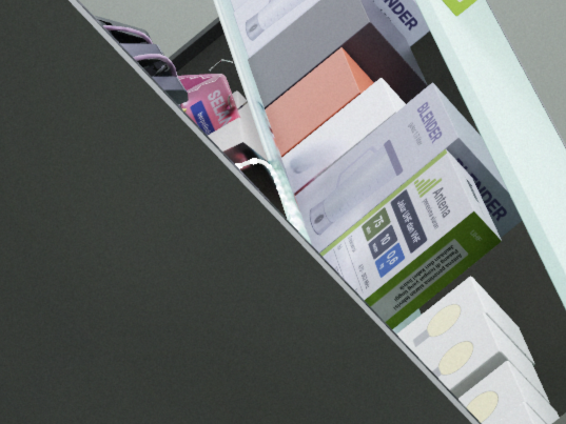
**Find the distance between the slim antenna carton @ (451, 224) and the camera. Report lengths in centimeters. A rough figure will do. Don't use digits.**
four hundred thirty-nine centimetres

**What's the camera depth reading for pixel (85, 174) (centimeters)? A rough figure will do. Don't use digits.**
three hundred thirty-eight centimetres

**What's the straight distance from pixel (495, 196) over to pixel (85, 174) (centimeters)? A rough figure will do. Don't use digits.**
one hundred thirty-three centimetres

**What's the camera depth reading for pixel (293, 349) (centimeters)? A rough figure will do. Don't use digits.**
three hundred fifty-one centimetres

